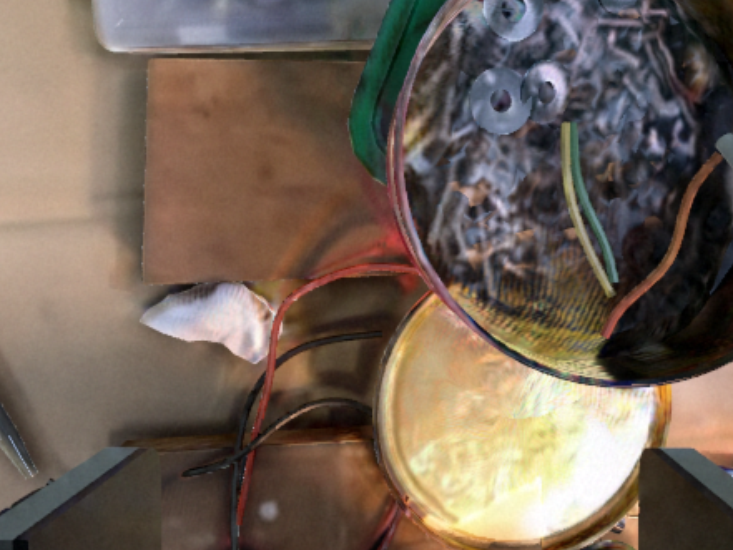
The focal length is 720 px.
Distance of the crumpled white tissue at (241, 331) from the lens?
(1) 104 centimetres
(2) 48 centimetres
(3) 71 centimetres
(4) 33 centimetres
(4)

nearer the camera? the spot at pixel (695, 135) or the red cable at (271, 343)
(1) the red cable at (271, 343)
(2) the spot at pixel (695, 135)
(2)

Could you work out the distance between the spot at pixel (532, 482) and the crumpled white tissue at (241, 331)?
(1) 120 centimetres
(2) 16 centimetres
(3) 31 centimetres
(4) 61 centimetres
(2)

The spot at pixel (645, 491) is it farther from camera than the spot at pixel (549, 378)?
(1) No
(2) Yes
(1)

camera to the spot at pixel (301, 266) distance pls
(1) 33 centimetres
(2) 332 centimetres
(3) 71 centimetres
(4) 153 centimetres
(1)

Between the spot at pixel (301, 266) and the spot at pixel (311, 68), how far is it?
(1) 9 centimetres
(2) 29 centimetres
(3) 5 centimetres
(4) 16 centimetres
(1)

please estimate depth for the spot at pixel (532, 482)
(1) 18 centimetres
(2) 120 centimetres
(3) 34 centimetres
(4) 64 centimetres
(3)

